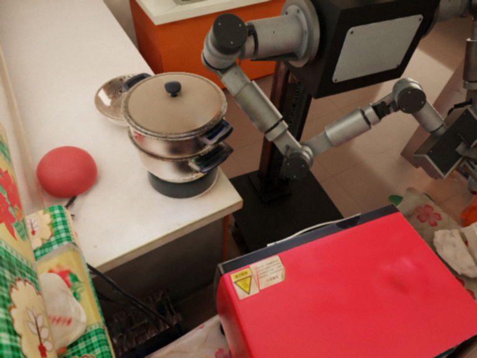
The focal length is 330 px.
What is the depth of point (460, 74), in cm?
179.1
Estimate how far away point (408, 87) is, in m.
0.681
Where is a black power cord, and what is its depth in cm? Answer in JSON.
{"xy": [163, 319], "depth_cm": 88.1}
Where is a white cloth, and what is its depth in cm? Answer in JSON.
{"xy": [463, 265], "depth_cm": 101.4}
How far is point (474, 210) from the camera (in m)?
1.492
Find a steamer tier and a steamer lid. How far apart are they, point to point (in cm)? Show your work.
Steamer tier: at (188, 150), depth: about 91.0 cm
Steamer lid: at (158, 115), depth: about 88.1 cm
Gap in the image plane: about 11.8 cm
Depth gap = 91.0 - 88.1 = 2.9 cm
Total distance = sqrt(gap in the image plane^2 + depth gap^2) = sqrt(11.8^2 + 2.9^2) = 12.2 cm
